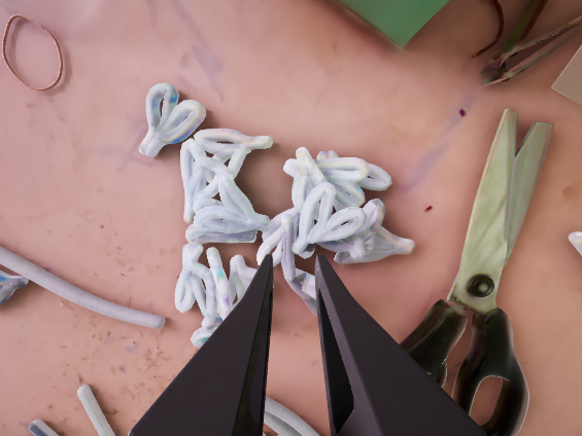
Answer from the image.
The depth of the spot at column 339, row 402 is 8.7 centimeters.
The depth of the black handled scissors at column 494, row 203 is 13.1 centimeters.
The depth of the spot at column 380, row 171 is 12.8 centimeters.
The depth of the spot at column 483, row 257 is 13.8 centimeters.
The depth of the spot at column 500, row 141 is 12.3 centimeters.
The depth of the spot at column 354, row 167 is 12.1 centimeters.
